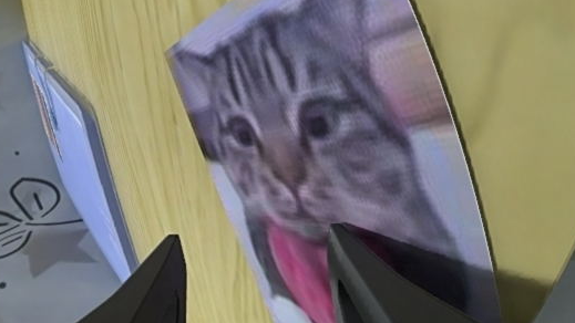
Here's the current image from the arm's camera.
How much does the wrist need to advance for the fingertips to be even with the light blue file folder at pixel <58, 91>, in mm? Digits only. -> 251
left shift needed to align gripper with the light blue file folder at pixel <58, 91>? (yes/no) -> Yes
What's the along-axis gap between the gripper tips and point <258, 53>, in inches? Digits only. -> 1.0
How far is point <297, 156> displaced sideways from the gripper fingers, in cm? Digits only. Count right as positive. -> 1.2
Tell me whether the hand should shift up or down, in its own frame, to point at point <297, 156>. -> up
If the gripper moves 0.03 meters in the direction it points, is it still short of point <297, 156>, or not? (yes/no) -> No
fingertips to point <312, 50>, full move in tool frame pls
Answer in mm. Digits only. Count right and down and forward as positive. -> (13, -51, 9)
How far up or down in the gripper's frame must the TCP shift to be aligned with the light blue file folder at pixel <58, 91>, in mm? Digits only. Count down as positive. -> 63
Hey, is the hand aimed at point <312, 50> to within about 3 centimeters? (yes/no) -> No
